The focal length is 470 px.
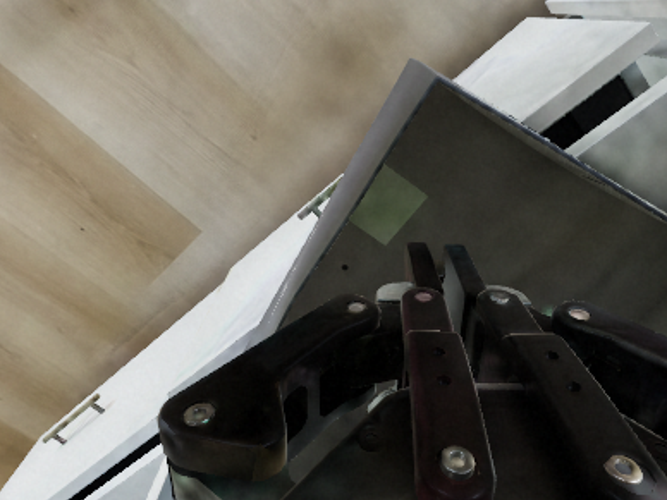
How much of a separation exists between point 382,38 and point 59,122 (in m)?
0.50

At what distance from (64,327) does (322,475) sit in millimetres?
984

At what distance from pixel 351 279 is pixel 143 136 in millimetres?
513

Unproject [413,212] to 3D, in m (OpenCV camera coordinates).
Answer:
(0.058, -0.028, 0.340)

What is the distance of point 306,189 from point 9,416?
839mm

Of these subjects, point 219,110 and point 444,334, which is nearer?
point 444,334

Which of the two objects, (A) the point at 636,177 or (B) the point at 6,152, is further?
(B) the point at 6,152

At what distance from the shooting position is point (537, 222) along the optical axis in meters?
0.34

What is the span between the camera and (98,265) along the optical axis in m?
0.84

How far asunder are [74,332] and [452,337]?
978 millimetres

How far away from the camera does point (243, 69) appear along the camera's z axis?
678 millimetres

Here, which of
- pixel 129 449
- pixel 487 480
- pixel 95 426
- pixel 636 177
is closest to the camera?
pixel 487 480

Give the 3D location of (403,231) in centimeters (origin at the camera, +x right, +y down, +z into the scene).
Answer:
(5.2, -1.4, 34.7)

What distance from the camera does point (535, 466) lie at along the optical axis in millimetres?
77

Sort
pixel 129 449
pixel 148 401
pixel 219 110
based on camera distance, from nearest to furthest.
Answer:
pixel 129 449 → pixel 148 401 → pixel 219 110

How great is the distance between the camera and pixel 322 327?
0.358 feet

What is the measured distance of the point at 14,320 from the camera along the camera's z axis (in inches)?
35.76

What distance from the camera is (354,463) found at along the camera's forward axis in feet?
0.26

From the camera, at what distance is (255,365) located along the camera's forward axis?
0.318 feet

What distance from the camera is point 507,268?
355 millimetres

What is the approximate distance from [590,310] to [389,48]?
2.017 ft

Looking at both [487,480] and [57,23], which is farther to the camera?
[57,23]

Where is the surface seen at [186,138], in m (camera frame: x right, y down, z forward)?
(-0.225, -0.172, 0.729)
